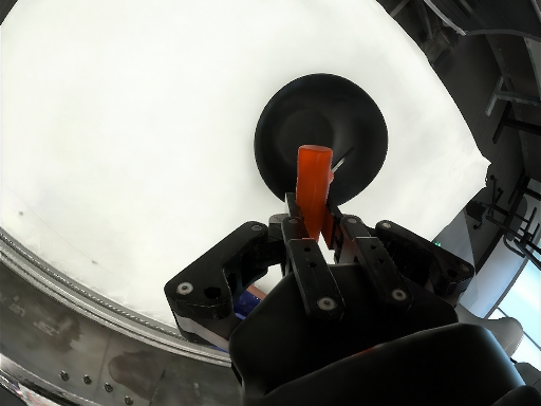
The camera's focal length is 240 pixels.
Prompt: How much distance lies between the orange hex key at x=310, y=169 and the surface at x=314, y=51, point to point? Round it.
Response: approximately 25 cm

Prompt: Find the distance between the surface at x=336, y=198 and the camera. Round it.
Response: approximately 32 cm

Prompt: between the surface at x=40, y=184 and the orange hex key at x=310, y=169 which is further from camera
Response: the surface at x=40, y=184

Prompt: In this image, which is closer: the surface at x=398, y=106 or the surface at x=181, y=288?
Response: the surface at x=181, y=288

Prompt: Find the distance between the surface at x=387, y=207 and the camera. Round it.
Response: approximately 42 cm

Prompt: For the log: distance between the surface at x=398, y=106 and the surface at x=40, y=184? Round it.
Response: approximately 59 cm

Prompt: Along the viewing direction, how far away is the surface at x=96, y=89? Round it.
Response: approximately 24 cm

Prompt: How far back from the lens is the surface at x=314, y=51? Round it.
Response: approximately 29 cm

